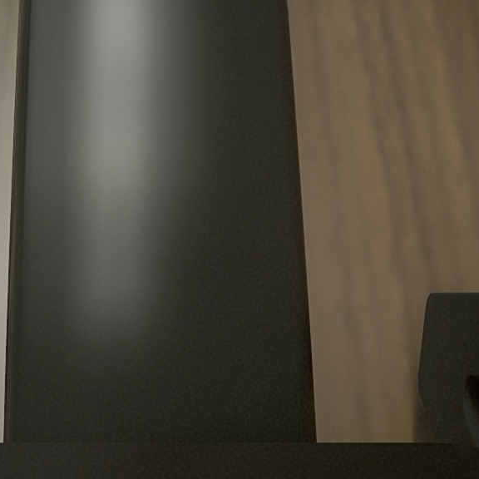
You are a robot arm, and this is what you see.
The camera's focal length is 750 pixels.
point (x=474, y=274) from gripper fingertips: 5.5 centimeters
